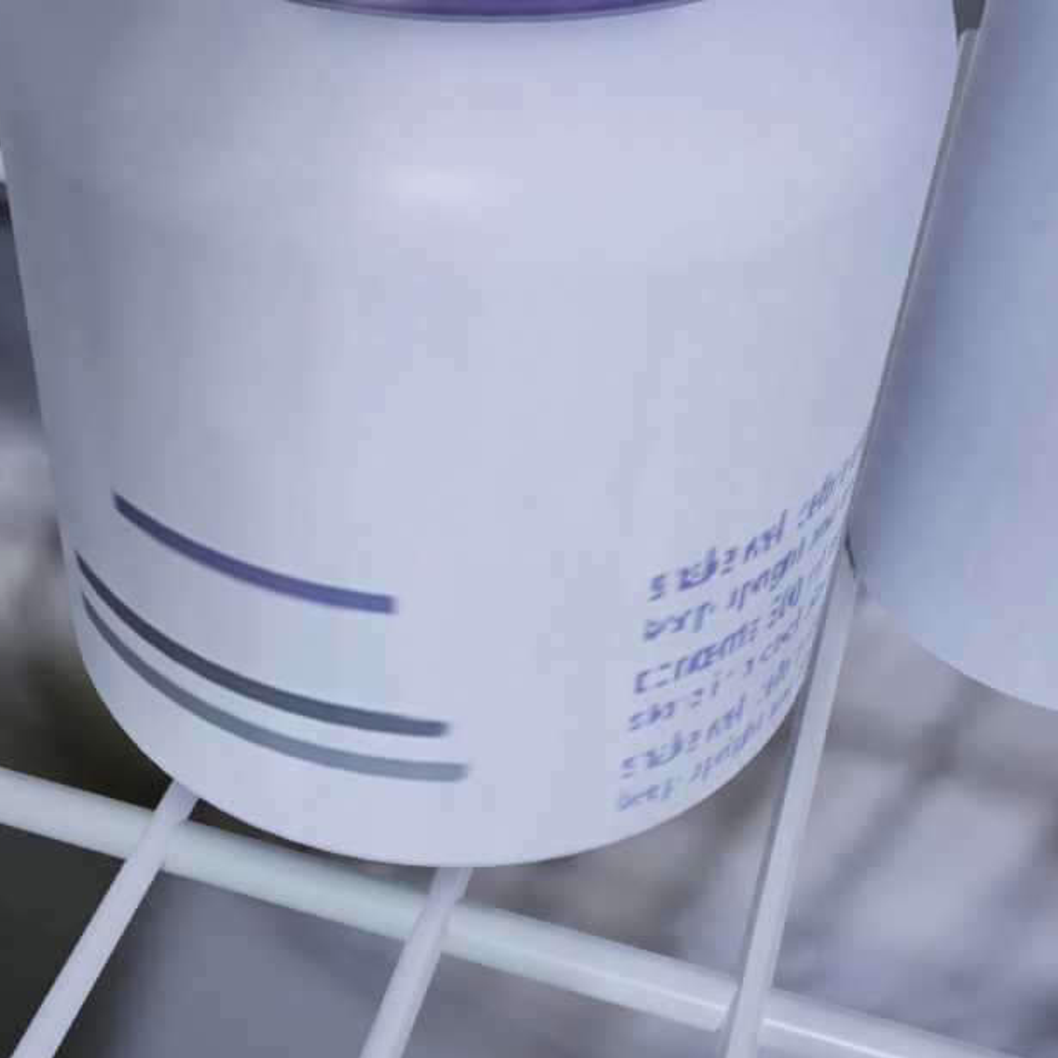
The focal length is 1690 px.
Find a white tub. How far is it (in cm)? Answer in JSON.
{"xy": [537, 406], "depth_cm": 11.5}
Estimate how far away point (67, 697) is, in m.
0.505
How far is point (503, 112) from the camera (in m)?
0.105
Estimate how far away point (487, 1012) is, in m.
0.522
